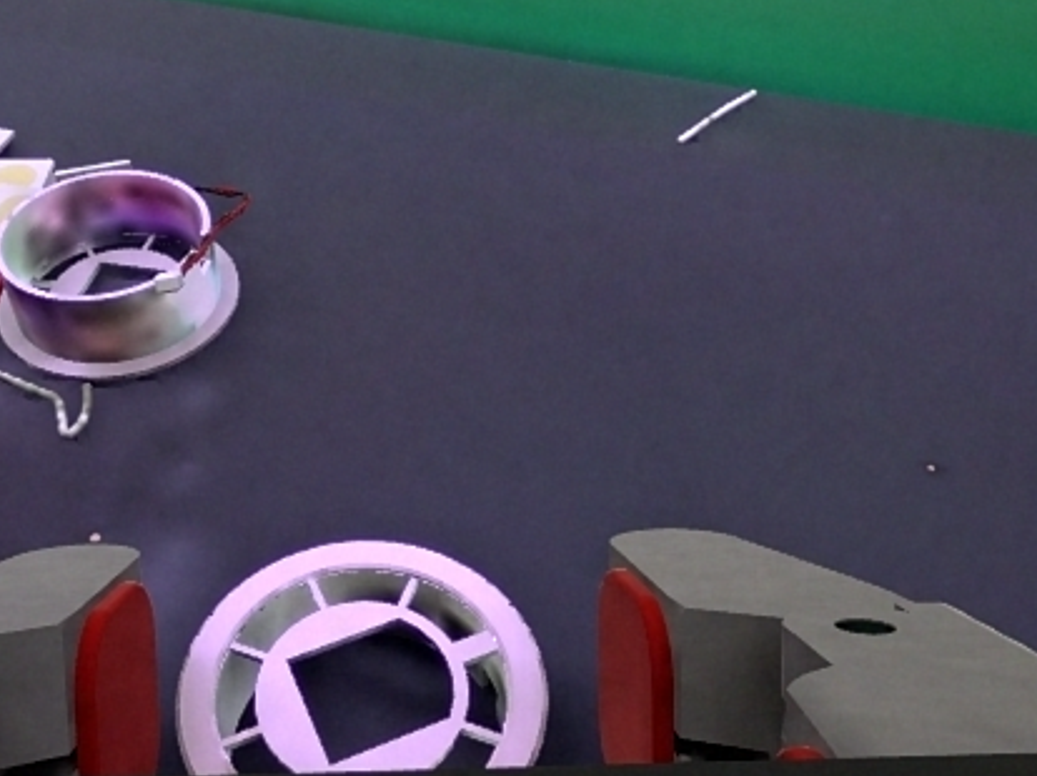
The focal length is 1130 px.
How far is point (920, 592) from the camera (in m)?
0.210
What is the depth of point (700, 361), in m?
0.254
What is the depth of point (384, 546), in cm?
19.4
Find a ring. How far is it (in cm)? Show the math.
Position in the image: (462, 614)
Opposite edges: (185, 661), (538, 651)
Apparent size = √((538 - 185)² + (661 - 651)²) = 353 px
Real size ≈ 5.6 cm
Distance = focal length × real size / apparent size = 1130 × 5.6 / 353 = 17.9 cm
